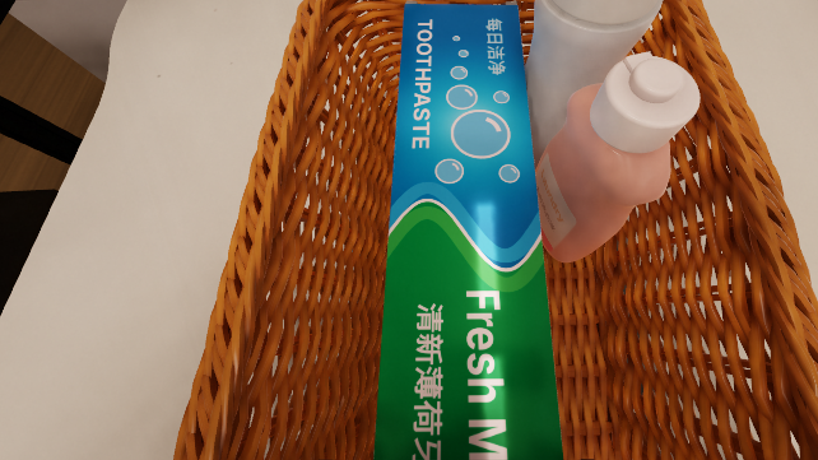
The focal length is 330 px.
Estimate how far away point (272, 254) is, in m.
0.121
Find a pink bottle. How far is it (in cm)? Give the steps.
Pixel: (576, 196)
Opposite edges: (547, 144), (628, 215)
Apparent size = sqrt((628 - 547)^2 + (215 - 144)^2) = 108 px
Actual size: about 4.5 cm
Depth = focal length * actual size / apparent size = 330 * 4.5 / 108 = 13.8 cm
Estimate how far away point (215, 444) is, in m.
0.091
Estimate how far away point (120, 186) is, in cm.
22.6
